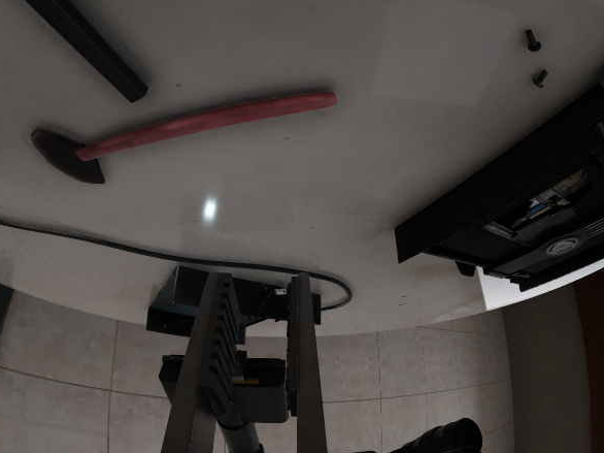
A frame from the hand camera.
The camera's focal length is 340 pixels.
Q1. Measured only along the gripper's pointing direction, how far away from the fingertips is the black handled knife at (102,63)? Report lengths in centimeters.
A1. 5.6

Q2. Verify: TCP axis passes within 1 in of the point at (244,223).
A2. No.

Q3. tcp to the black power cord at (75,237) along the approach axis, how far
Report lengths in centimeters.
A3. 12.0

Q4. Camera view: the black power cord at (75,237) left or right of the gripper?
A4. left

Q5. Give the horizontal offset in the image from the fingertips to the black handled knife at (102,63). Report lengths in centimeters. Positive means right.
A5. -6.5

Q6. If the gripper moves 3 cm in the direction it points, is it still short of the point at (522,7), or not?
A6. Yes.

